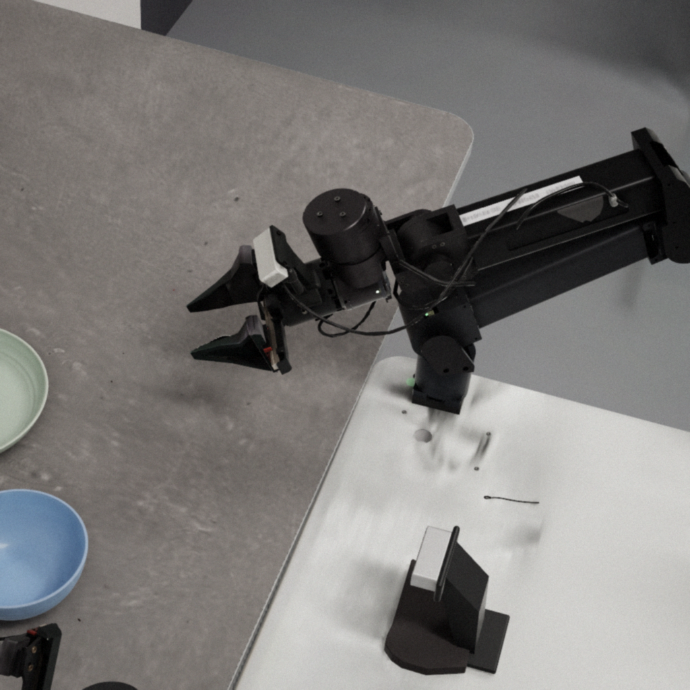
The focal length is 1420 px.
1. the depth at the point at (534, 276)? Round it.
5 ft.
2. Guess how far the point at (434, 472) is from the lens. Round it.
5 ft.
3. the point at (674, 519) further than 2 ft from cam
Yes.
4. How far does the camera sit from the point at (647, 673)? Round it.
4 ft.
